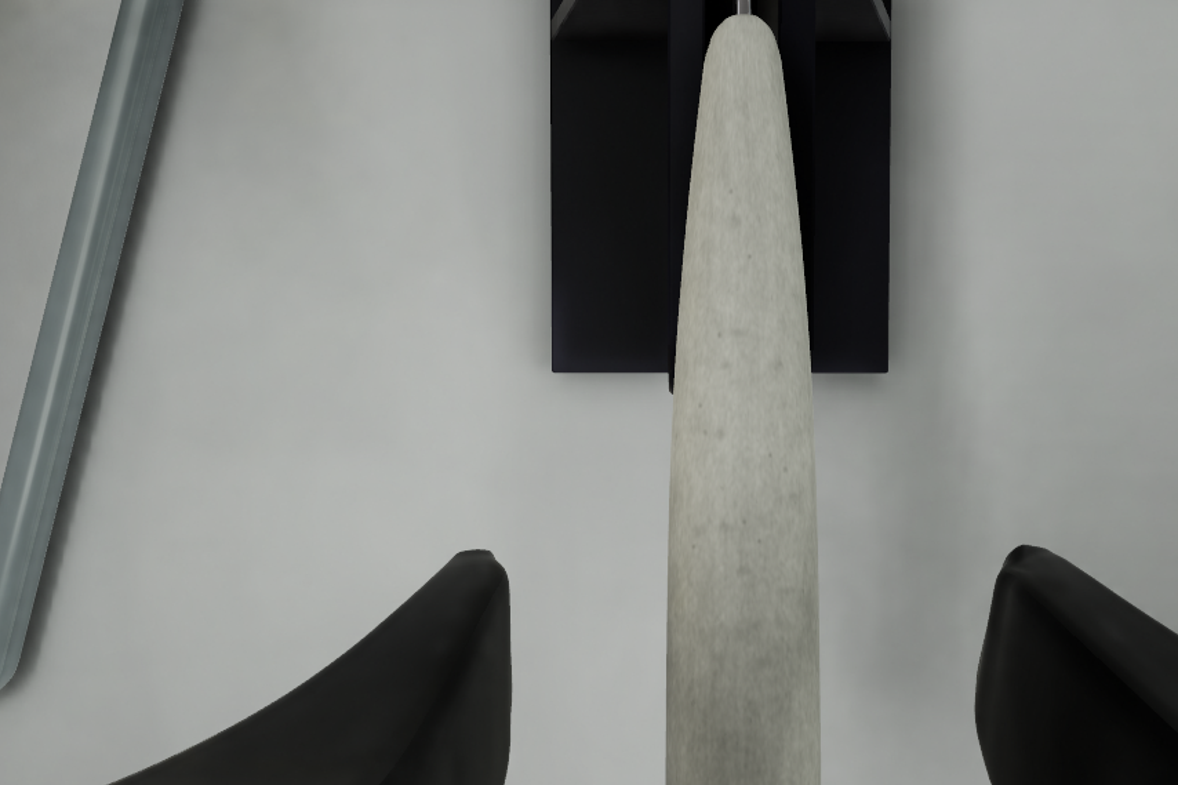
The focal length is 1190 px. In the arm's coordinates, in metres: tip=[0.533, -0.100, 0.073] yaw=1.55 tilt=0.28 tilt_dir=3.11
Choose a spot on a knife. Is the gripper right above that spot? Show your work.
Knife: pixel (744, 380)
Going straight down, the gripper lands at: (758, 628)
Error right in the image: about -0.002 m
Error up in the image: about 0.028 m
Image right, in the arm's axes = (cos(yaw), sin(yaw)) = (cos(1.55), sin(1.55)) = (0.021, 1.000)
Image up, in the arm's axes = (-sin(yaw), cos(yaw)) = (-1.000, 0.021)
Move = error right * image right + error up * image up = -0.002 * (0.021, 1.000) + 0.028 * (-1.000, 0.021) = (-0.028, -0.001) m
Target = tip + move = (0.533, -0.100) + (-0.028, -0.001) = (0.505, -0.101) m
Length of the move = sqrt((-0.028)^2 + (-0.001)^2) = 0.028 m
Lined up (within 0.02 m)? 0.028 >= 0.02, so no
